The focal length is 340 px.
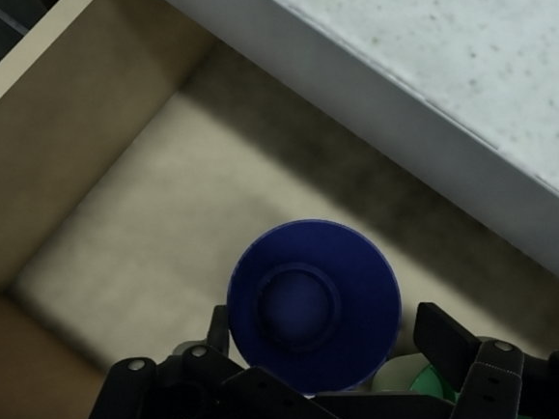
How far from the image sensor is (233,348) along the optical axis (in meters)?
0.224

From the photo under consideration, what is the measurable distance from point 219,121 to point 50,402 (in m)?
0.214

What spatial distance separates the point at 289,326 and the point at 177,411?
0.123m

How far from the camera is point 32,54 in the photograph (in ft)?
0.541

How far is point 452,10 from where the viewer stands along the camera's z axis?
0.112m

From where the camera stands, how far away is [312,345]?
0.197 m

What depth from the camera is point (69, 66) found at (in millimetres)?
182

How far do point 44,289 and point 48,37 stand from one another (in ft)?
0.517

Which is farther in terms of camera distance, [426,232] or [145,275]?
[426,232]

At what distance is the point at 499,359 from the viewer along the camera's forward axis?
0.103 meters

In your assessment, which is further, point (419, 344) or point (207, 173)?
point (207, 173)

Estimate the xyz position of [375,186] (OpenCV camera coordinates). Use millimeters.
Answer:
(70, -13, 270)

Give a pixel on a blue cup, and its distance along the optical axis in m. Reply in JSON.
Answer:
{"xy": [323, 336], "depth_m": 0.199}

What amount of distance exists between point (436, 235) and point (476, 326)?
0.072m

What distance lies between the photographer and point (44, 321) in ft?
0.713

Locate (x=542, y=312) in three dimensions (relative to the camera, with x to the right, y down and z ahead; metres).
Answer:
(0.190, 0.078, 0.251)

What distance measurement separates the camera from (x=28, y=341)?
18.4 centimetres

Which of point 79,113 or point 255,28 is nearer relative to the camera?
point 255,28
